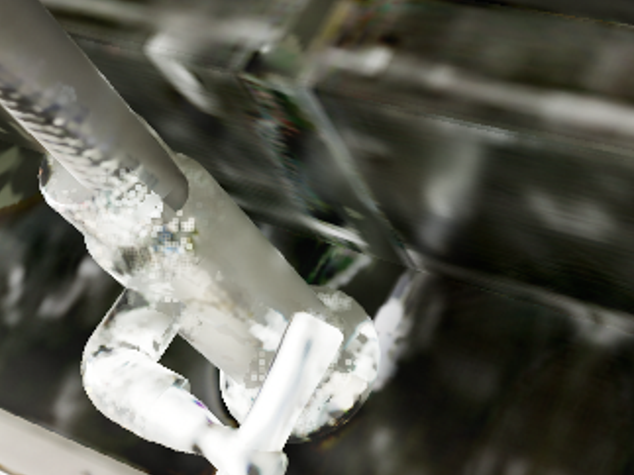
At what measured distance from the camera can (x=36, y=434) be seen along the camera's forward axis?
0.290 meters

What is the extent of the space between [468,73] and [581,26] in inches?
0.90

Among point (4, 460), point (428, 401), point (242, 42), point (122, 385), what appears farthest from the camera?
point (4, 460)

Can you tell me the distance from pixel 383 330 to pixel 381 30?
0.088 metres

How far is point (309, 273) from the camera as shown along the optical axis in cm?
28.6

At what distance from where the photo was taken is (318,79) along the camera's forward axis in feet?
0.688

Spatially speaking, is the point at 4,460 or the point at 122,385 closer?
the point at 122,385

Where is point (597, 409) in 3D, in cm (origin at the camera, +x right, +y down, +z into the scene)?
(6.6, 4.0, 23.8)

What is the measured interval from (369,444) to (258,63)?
98mm

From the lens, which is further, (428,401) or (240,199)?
(240,199)

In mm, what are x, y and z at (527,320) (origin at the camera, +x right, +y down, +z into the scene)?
(53, 21, 255)

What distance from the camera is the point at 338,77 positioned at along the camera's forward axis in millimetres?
208

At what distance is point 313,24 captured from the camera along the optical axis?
21.8 centimetres

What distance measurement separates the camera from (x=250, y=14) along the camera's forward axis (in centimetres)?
22.6

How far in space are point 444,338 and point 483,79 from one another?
8.7cm

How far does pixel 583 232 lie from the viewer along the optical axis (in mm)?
208

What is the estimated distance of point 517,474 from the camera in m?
0.237
